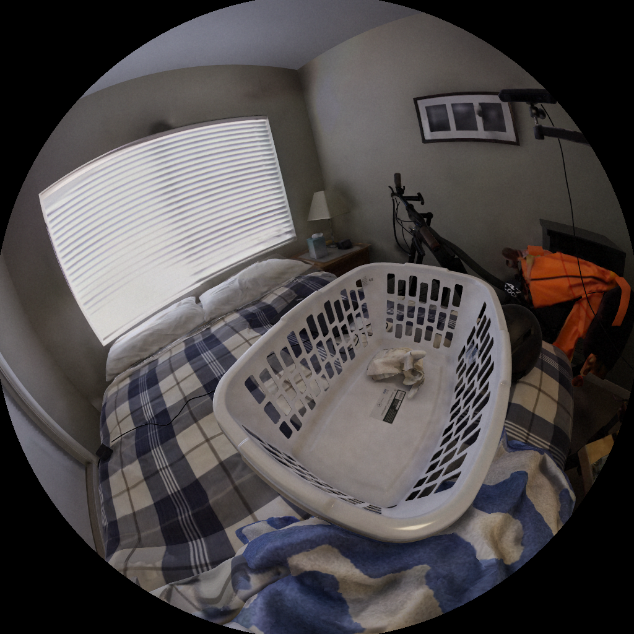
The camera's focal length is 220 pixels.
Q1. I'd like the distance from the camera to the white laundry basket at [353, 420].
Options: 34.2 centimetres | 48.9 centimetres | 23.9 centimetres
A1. 48.9 centimetres

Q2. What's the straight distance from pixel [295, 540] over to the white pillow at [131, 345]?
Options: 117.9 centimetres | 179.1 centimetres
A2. 117.9 centimetres

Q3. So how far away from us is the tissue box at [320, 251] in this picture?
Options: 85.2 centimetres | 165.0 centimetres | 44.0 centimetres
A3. 165.0 centimetres

